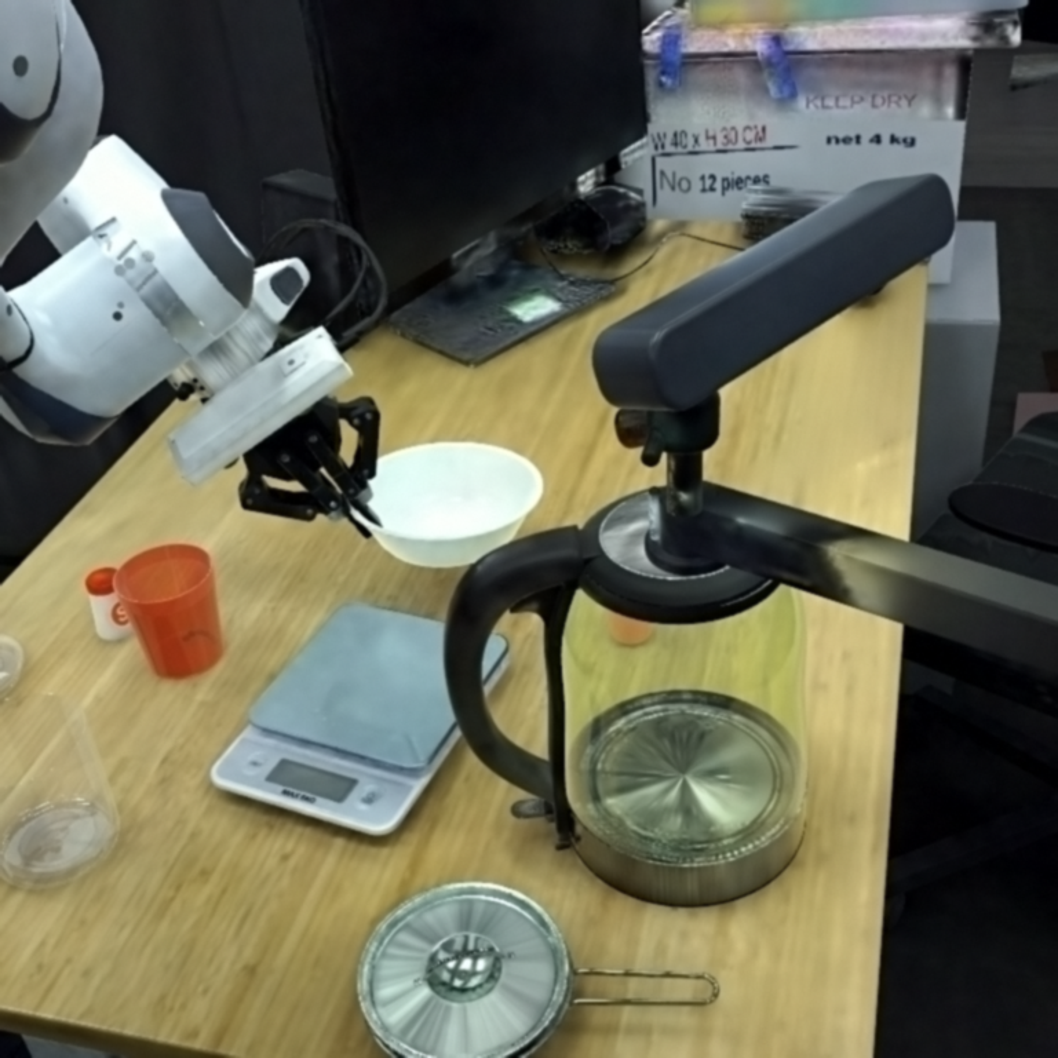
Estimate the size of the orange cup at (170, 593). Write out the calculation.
Real span ≈ 10.6 cm
Endpoints: (152, 548), (202, 673)
Span in pixels = √((202 - 152)² + (673 - 548)²) = 135 px
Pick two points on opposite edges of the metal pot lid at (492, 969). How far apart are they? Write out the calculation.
Real span ≈ 12.1 cm
Endpoints: (358, 969), (568, 969)
Span in pixels = 568 - 358 = 210 px
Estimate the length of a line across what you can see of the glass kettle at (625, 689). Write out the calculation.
Real span ≈ 25.0 cm
Endpoints: (625, 495), (625, 894)
Span in pixels = 894 - 495 = 399 px
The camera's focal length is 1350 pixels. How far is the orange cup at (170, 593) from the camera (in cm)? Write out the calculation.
Depth = focal length · real span / span in pixels = 1350 · 10.6 / 135 = 106.0 cm
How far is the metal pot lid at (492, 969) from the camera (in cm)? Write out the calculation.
Depth = focal length · real span / span in pixels = 1350 · 12.1 / 210 = 77.8 cm
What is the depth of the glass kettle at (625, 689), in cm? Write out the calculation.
Depth = focal length · real span / span in pixels = 1350 · 25.0 / 399 = 84.6 cm
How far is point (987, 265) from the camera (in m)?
1.81
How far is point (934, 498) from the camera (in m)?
1.84
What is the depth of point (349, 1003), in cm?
79.4
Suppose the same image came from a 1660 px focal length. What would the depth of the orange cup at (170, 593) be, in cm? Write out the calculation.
Depth = focal length · real span / span in pixels = 1660 · 10.6 / 135 = 130.3 cm
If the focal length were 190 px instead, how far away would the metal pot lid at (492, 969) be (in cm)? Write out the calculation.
Depth = focal length · real span / span in pixels = 190 · 12.1 / 210 = 10.9 cm
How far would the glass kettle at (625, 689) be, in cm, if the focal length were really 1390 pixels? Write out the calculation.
Depth = focal length · real span / span in pixels = 1390 · 25.0 / 399 = 87.1 cm
